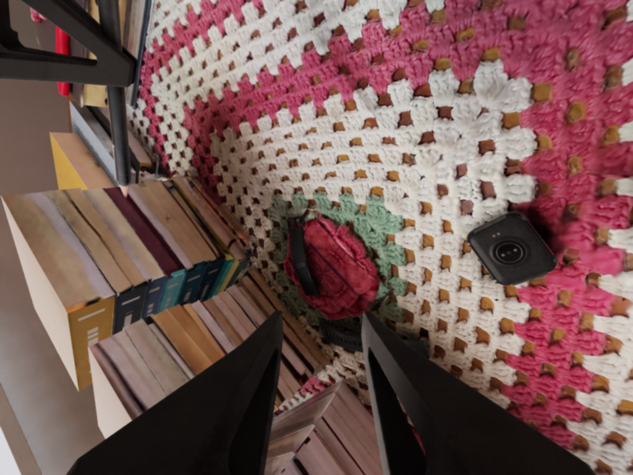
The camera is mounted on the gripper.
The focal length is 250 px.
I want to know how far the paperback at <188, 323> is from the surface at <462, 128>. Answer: 277 millimeters
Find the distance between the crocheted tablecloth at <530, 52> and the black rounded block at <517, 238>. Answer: 106 millimeters
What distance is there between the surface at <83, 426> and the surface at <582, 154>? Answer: 807 millimeters
